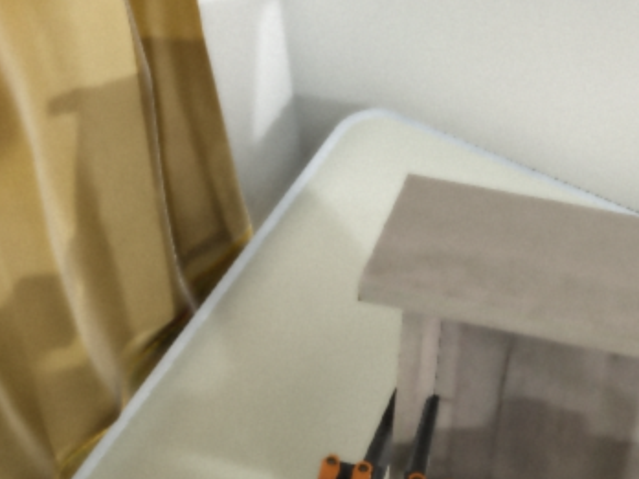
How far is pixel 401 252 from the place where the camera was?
64.1cm

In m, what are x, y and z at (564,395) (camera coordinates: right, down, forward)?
(0.154, 0.098, 0.727)

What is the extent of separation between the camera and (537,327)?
603mm

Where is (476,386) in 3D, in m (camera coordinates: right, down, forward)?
(0.100, 0.094, 0.744)

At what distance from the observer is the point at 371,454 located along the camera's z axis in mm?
687

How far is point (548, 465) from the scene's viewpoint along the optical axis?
2.507 feet

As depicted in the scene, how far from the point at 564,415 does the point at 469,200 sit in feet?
0.521

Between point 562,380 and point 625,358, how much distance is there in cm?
4.4

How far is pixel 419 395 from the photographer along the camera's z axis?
68.4cm

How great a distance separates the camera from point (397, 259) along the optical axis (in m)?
0.636

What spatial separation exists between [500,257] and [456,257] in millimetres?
25

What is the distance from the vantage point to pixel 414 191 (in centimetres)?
69.1

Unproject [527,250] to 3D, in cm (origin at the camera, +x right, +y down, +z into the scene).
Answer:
(11.6, 0.6, 64.6)

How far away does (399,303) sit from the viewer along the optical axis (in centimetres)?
62.1

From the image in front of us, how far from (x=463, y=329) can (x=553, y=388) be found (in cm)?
6.8

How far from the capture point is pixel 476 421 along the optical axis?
2.497 ft

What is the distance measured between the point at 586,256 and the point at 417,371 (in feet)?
0.378
